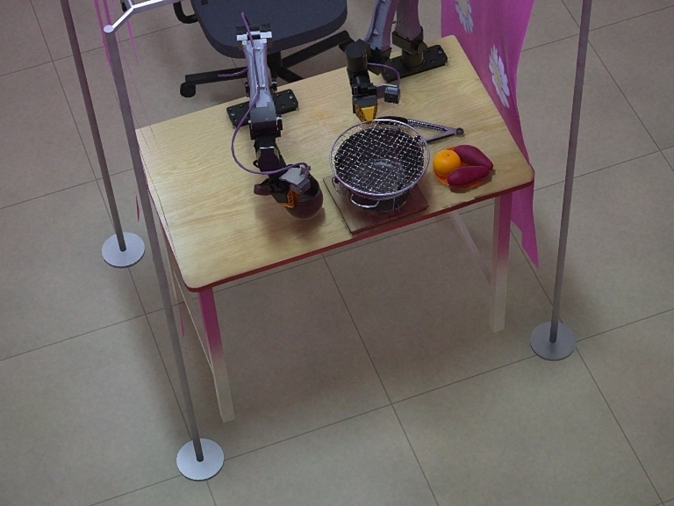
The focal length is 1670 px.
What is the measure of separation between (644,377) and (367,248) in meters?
0.984

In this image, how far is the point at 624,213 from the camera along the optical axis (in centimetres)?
543.8

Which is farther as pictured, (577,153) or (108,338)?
(577,153)

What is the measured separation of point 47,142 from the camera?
5739 mm

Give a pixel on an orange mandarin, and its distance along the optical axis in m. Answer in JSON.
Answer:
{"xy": [441, 164], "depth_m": 4.552}

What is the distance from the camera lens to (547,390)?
5035 mm

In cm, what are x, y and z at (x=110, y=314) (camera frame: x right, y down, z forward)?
(-71.8, 19.3, 528.2)

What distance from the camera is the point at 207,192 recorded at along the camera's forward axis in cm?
460.3

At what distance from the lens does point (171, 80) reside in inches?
232.04

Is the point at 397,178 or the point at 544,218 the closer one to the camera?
the point at 397,178

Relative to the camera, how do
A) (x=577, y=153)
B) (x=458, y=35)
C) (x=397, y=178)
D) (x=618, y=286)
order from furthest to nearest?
(x=577, y=153) > (x=618, y=286) > (x=458, y=35) > (x=397, y=178)

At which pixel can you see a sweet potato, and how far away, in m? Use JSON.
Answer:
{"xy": [464, 153], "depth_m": 4.584}

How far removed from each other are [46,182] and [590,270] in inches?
72.27

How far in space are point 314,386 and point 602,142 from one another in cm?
135.4

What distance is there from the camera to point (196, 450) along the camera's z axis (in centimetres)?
487.0

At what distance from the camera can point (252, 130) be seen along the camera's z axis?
431.2 cm

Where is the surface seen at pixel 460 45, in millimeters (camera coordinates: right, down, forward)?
(365, -614, 4935)

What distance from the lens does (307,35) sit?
17.563ft

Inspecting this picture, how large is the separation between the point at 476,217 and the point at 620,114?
0.673 metres
